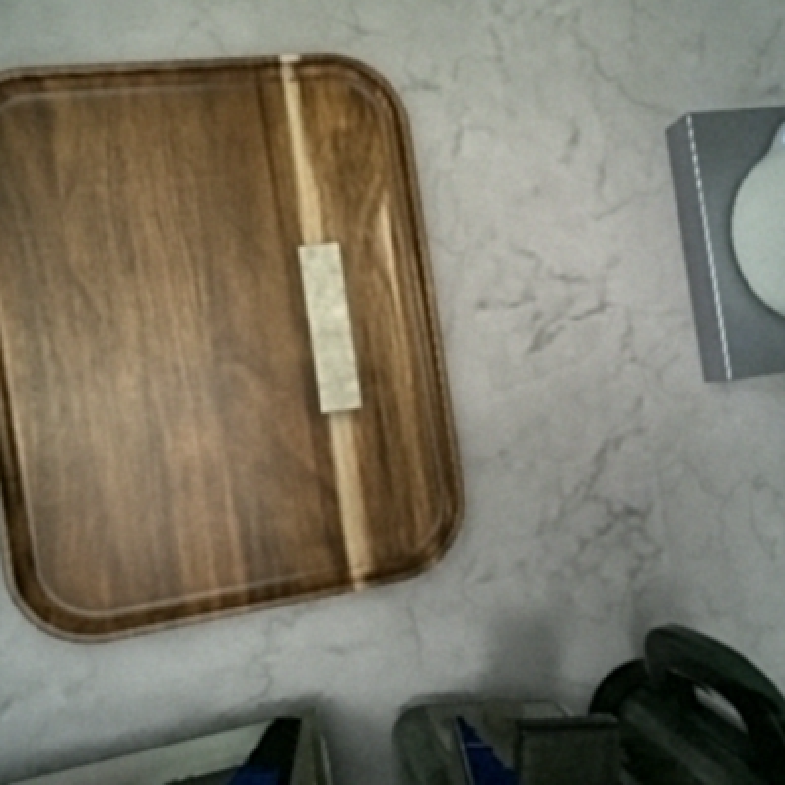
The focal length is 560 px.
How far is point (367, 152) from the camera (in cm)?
43.2
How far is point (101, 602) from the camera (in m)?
0.391
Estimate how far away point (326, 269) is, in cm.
41.2
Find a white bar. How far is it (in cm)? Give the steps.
Position in the image: (326, 334)
Edge pixels: (317, 244), (341, 409)
Span in the image = sqrt((341 - 317)**2 + (409 - 244)**2) = 167 px
Actual span ~ 12.2 cm
Depth = focal length * actual span / span in the image = 560 * 12.2 / 167 = 40.9 cm
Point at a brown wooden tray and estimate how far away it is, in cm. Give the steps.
Position in the image: (146, 509)
Edge pixels: (166, 61), (245, 615)
Span in the image = sqrt((245 - 166)**2 + (615 - 61)**2) = 560 px
Actual span ~ 40.3 cm
Depth = focal length * actual span / span in the image = 560 * 40.3 / 560 = 40.3 cm
